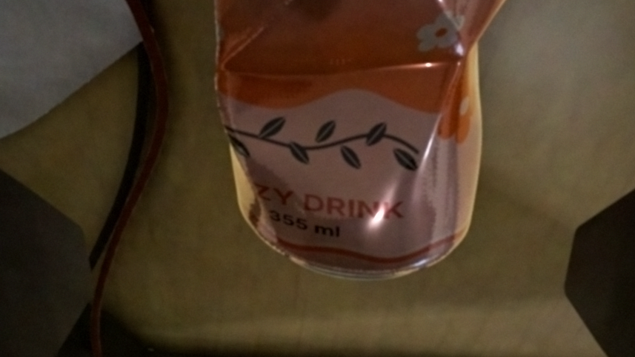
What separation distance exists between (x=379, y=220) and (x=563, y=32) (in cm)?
8.1

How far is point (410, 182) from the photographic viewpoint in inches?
5.39

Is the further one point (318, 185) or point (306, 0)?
point (318, 185)

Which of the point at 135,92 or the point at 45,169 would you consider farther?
the point at 45,169

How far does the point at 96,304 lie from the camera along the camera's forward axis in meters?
0.27

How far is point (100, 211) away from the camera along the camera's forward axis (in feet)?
0.83

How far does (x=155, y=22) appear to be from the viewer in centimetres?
19.4

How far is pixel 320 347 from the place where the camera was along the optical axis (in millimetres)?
289

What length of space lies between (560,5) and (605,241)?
0.11 m

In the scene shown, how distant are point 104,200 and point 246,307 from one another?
7.9 centimetres

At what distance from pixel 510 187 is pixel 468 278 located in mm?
49

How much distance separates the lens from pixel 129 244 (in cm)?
26.3

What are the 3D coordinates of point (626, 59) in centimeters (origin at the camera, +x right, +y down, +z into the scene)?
(8.7, -3.3, 17.7)

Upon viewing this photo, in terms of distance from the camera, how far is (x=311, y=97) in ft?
0.43

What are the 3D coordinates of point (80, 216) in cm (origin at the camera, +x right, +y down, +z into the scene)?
(-9.9, 1.6, 25.7)

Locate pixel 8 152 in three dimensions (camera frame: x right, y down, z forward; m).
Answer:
(-0.119, -0.010, 0.240)

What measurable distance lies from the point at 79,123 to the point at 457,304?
6.45 inches

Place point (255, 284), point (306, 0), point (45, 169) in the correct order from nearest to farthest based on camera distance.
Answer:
point (306, 0), point (45, 169), point (255, 284)

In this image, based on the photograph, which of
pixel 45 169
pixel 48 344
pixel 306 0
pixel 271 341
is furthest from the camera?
pixel 271 341

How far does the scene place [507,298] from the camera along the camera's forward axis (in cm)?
24.7

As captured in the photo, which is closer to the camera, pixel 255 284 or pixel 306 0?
pixel 306 0

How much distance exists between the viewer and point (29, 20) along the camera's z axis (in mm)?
198

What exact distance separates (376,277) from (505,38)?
0.257 ft
